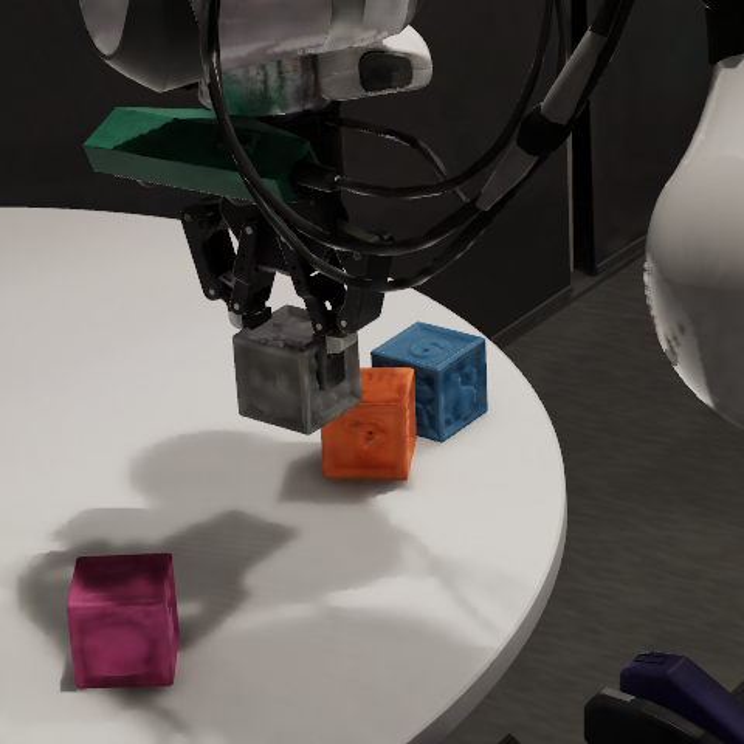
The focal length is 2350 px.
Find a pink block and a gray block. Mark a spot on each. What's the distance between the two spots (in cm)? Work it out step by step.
Pink block: at (126, 640), depth ≈ 127.0 cm
Gray block: at (285, 346), depth ≈ 138.2 cm
Difference in the image plane ≈ 18.5 cm
Depth difference = 138.2 - 127.0 = 11.2 cm
Total distance = sqrt(difference in the image plane^2 + depth difference^2) = sqrt(18.5^2 + 11.2^2) = 21.6 cm
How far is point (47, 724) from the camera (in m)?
1.26
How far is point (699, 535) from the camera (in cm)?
287.6
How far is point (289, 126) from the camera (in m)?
1.31
